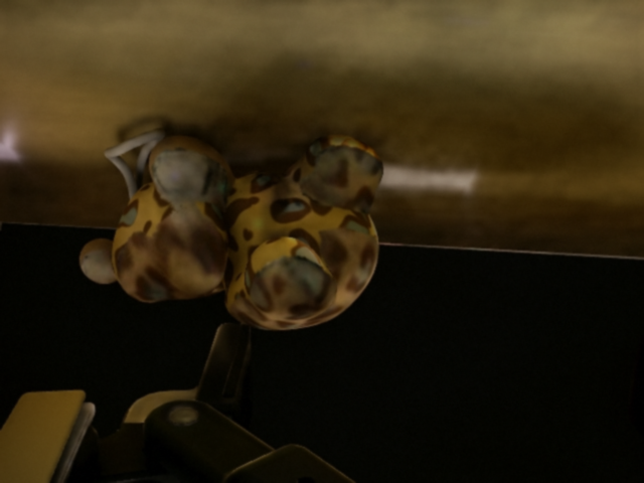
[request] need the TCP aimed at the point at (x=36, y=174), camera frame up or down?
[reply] Up.
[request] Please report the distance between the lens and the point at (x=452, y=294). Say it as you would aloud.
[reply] Twenty-two centimetres.
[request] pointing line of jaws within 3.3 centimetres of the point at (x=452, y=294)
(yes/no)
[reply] Yes.
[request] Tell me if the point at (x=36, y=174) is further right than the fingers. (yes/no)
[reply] No.
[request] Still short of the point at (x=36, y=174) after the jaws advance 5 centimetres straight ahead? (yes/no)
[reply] No.
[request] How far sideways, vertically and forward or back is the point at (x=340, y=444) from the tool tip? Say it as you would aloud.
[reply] Two centimetres left / four centimetres down / two centimetres forward.
